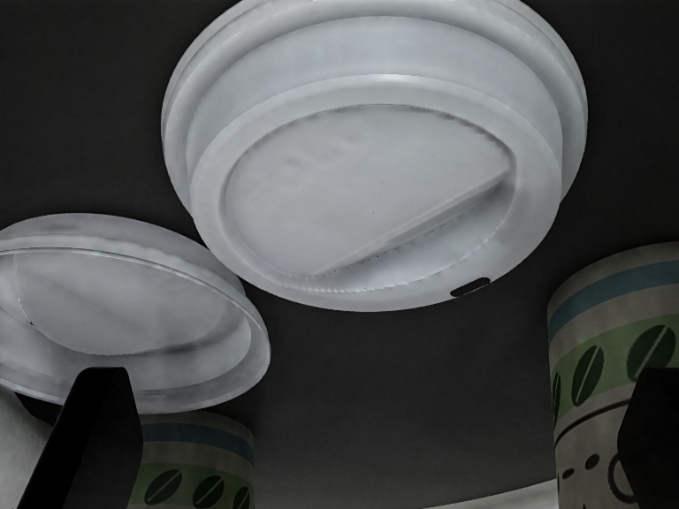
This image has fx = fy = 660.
<question>How far is the point at [213, 293] from where the picture was taken, in inches?</question>
<answer>7.5</answer>
<question>Let me know the depth of the point at [662, 508]. (in inches)</question>
<answer>4.0</answer>
<question>What's farther from the viewpoint: the white lid at [307, 178] or the point at [482, 499]?</question>
<answer>point at [482, 499]</answer>
